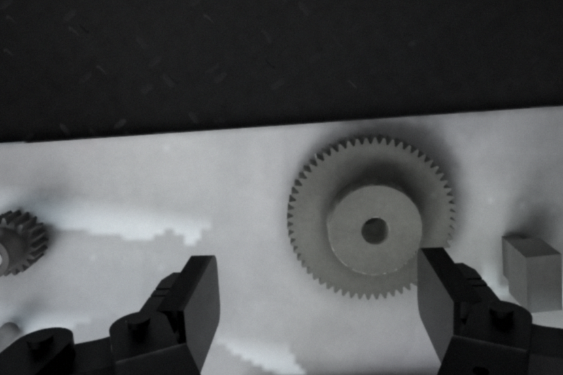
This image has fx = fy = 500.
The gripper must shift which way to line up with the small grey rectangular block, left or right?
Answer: Compared with the jaws, the small grey rectangular block is off to the right.
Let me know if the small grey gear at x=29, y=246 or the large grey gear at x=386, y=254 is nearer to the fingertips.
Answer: Of the large grey gear at x=386, y=254 and the small grey gear at x=29, y=246, the fingertips are closer to the large grey gear.
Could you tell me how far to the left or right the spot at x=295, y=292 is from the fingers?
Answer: To be in line with the spot at x=295, y=292, the fingertips should slide 0.8 centimetres left.
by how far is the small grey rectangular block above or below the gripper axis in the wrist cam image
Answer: Seen from the wrist camera, the small grey rectangular block sits off the gripper axis vertically, at 1.1 centimetres down.
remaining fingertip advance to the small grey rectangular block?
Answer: In the pointing direction, the distance still to close between the jaws and the small grey rectangular block is 2.3 centimetres.
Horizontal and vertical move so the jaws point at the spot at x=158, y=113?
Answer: The alignment correction needed for the spot at x=158, y=113 in the gripper's own frame is 6.1 centimetres left and 4.6 centimetres up.
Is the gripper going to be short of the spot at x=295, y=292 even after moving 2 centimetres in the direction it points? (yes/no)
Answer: Yes.
